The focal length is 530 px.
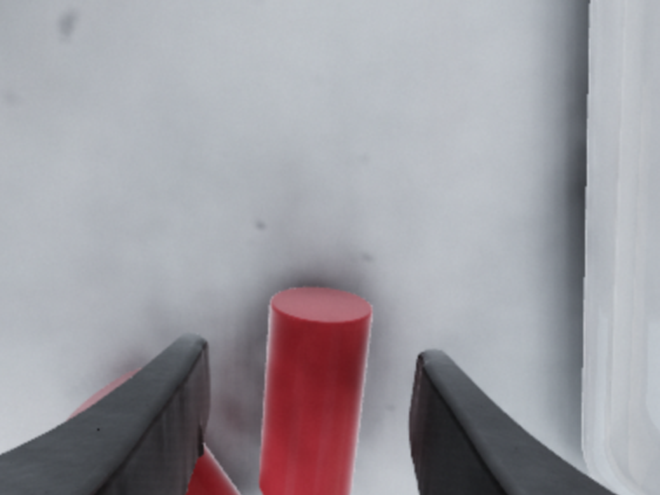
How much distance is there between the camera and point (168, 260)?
0.133m

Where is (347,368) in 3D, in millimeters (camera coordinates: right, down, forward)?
(4, 27, 117)

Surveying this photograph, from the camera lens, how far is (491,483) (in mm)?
70

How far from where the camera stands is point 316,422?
0.387ft

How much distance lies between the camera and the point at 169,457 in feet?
0.299

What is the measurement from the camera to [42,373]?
0.459 ft

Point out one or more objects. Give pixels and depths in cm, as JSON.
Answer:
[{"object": "red cylinder", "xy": [298, 455], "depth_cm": 12.0}]

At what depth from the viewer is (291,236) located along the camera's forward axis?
133mm

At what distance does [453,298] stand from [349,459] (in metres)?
0.048

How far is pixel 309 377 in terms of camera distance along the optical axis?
4.54 inches

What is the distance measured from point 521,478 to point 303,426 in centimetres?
5.9

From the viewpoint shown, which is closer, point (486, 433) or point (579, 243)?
point (486, 433)

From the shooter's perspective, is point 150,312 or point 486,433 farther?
point 150,312

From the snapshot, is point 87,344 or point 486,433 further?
point 87,344

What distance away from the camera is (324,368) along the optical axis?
0.377ft

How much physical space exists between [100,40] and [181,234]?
0.154 feet

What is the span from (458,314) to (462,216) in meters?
0.026

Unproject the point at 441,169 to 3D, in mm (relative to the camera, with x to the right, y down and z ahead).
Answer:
(27, -18, 130)
